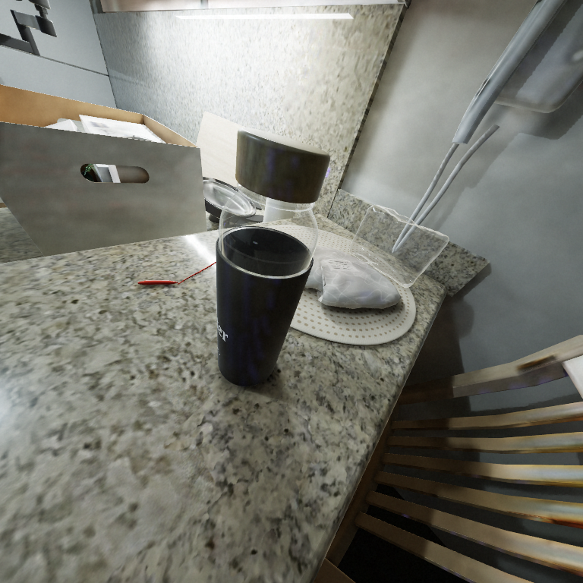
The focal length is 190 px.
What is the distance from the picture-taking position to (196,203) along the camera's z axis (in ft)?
1.628

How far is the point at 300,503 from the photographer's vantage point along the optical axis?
0.167 meters

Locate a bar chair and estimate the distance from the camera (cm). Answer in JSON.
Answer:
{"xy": [523, 372], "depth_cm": 38.2}

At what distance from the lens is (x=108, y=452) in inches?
6.38

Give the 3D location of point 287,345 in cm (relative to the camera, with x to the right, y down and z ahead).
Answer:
(-0.6, 7.8, 27.9)

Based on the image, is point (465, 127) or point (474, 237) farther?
point (474, 237)

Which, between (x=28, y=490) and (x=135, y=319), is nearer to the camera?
(x=28, y=490)

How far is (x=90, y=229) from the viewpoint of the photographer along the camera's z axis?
0.390 metres

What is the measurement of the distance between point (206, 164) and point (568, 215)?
127.5 centimetres

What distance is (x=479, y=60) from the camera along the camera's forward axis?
39.0cm

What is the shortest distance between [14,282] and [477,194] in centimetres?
84.6

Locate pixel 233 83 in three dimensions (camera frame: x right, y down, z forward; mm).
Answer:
(-242, -866, 812)

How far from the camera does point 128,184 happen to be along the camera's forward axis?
388mm

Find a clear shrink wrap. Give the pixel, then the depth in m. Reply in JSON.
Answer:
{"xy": [403, 239], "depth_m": 0.423}

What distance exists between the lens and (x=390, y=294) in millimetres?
386

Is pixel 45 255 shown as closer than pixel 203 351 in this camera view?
No

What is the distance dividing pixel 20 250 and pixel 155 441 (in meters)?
0.591

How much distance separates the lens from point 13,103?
1.500 ft

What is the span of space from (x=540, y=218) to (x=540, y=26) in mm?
307

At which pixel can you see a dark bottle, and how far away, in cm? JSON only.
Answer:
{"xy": [265, 228], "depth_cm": 10.5}
